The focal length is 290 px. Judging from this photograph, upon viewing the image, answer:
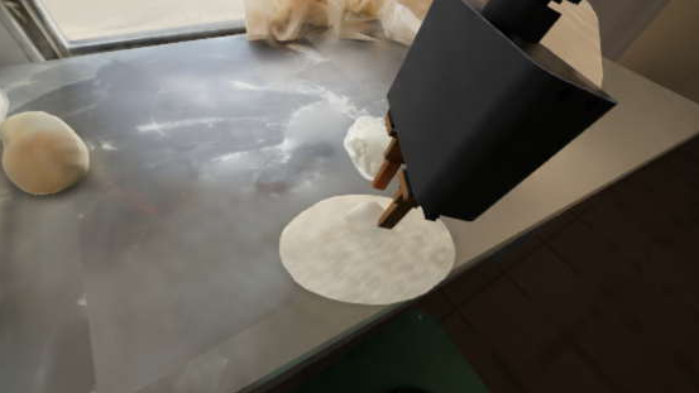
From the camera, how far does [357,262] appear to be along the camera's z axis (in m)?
0.281

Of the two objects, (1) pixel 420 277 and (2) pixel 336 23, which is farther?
(2) pixel 336 23

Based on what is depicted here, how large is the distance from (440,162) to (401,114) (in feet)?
0.248

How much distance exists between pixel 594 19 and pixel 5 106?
41.75 inches

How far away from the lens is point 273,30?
2.014 ft

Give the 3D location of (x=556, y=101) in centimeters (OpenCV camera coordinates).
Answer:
(8.2, -3.8, 11.8)

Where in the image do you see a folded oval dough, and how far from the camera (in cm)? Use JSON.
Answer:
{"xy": [41, 166], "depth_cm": 32.5}

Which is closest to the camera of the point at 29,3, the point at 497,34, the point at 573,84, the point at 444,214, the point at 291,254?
the point at 573,84

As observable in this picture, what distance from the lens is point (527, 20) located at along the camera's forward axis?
0.145 m

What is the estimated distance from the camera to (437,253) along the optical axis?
30.8 centimetres

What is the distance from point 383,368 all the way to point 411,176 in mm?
736

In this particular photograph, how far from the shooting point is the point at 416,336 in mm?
810

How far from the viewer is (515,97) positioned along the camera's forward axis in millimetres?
120

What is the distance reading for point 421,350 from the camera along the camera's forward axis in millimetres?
790

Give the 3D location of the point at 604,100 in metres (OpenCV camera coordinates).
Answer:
(0.102, -0.038, 0.118)

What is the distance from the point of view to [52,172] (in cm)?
32.7

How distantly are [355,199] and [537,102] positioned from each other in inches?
9.28

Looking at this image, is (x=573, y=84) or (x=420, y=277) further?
(x=420, y=277)
